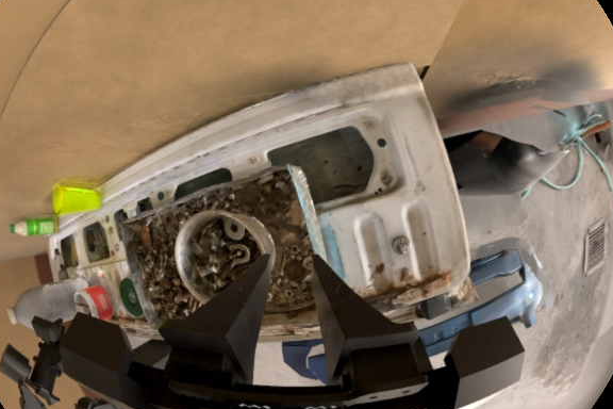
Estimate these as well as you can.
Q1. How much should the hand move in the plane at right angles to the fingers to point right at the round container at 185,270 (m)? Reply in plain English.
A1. 0.158 meters to the left and 0.147 meters down, then it's aligned.

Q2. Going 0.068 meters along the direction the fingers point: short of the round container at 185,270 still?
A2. yes

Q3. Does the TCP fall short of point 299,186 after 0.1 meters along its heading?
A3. yes

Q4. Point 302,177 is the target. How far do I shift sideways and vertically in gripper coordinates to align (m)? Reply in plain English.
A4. Aligning the claw with point 302,177 in the end effector's frame takes 0.011 meters to the right and 0.059 meters down.

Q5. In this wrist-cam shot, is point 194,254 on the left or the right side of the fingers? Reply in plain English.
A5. I'd say left.

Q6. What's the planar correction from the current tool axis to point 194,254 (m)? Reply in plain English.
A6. Aligning the claw with point 194,254 in the gripper's frame takes 0.153 meters to the left and 0.143 meters down.

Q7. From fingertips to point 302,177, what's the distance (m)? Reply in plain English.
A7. 0.245 meters, roughly.

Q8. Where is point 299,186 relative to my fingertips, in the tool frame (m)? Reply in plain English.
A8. The hand-frame displacement from the fingertips to point 299,186 is 0.006 meters to the right, 0.062 meters down and 0.211 meters forward.

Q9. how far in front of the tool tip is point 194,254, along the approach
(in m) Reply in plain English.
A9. Point 194,254 is 0.150 meters ahead.

